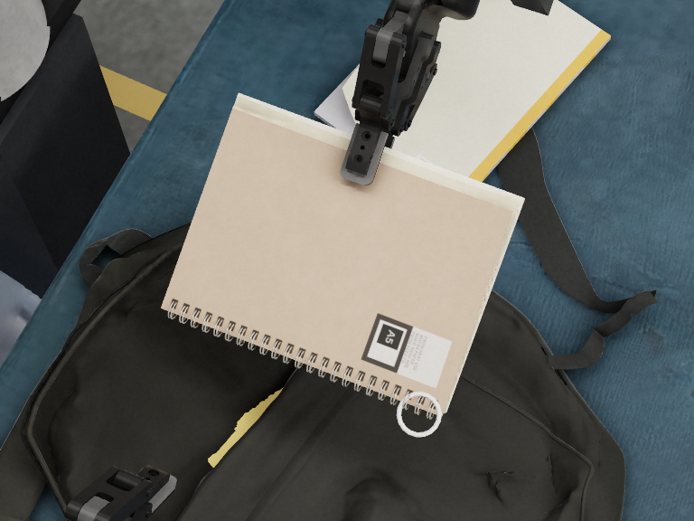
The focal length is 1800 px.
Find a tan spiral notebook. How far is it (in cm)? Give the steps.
Location: (410, 284)
Edges: (194, 216), (479, 321)
Apparent size = sqrt((479 - 194)^2 + (321 - 216)^2) = 304 px
True size ≈ 20.7 cm
Distance from the camera = focal length * true size / apparent size = 1800 * 20.7 / 304 = 122.6 cm
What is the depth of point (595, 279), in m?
1.407
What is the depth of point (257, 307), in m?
1.208
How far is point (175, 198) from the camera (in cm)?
145.6
